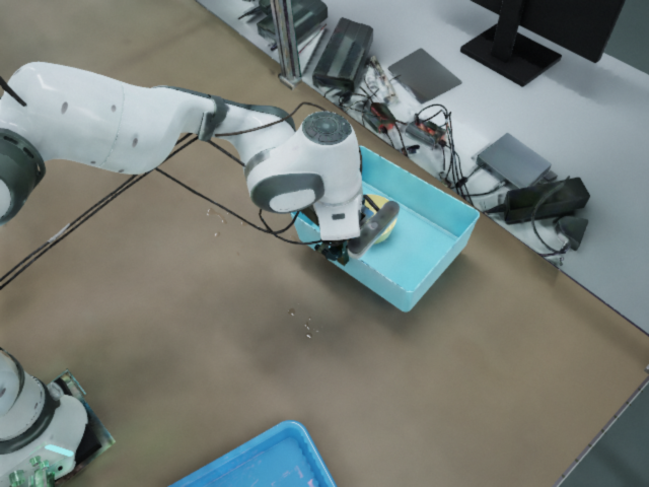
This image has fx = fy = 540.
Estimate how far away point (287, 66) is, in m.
1.541
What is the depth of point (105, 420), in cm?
104.4
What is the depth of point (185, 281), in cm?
121.7
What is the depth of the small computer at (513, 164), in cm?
136.8
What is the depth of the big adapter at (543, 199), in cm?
131.0
